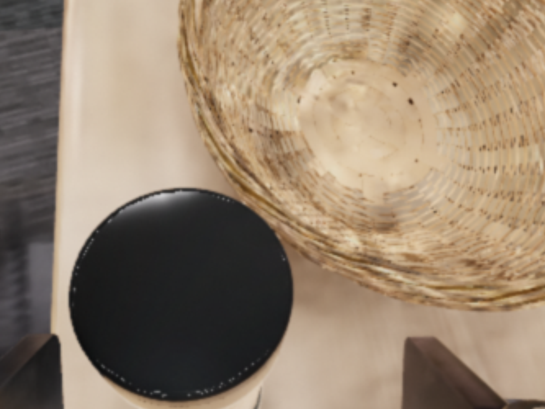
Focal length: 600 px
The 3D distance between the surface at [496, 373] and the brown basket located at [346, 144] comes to twelve centimetres.
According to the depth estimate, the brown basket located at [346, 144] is thirty centimetres from the camera.
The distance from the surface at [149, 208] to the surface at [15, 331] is one hundred twenty-four centimetres.
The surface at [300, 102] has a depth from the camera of thirty-one centimetres.
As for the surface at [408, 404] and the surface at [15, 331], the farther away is the surface at [15, 331].
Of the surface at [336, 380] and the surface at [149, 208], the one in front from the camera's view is the surface at [149, 208].
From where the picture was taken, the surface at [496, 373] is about twenty-five centimetres away.
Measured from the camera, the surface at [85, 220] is twenty-seven centimetres away.
